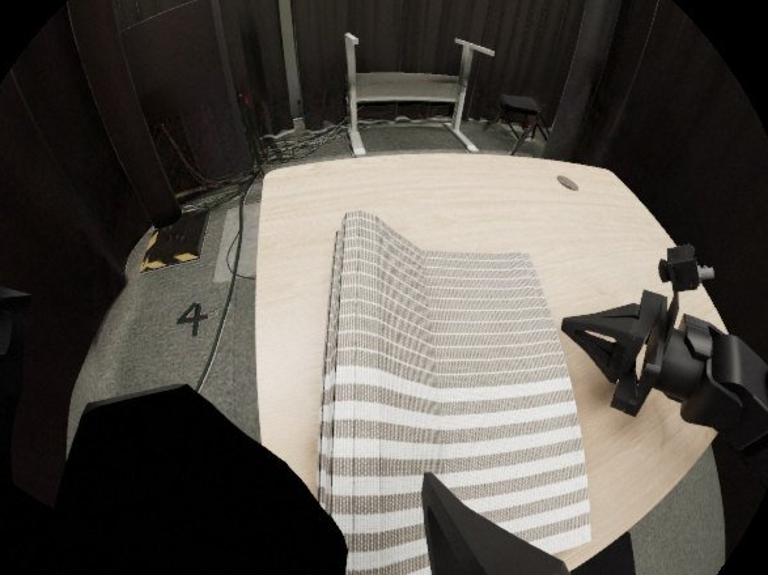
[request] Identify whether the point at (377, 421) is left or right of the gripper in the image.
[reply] right
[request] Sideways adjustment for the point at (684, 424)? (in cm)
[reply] 41.2 cm to the right
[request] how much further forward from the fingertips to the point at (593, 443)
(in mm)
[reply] 87 mm
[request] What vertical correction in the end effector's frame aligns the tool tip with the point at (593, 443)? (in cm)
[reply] 7.8 cm down
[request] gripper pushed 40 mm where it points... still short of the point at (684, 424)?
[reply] yes
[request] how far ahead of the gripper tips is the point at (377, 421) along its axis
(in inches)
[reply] 2.3 in
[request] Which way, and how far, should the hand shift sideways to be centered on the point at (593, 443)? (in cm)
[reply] 22.7 cm to the right
